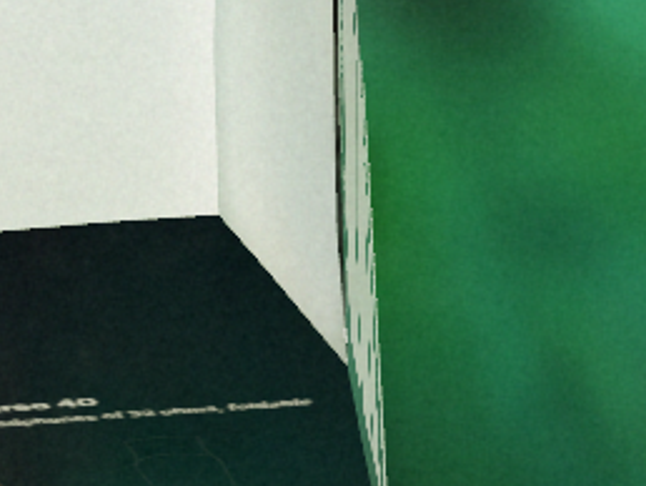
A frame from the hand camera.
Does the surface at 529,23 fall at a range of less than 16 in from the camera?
no

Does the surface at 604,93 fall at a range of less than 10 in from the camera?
no

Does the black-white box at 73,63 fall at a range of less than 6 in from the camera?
no

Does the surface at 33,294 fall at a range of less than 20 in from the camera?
yes

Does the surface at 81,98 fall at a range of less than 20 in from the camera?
yes

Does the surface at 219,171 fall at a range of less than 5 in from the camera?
no

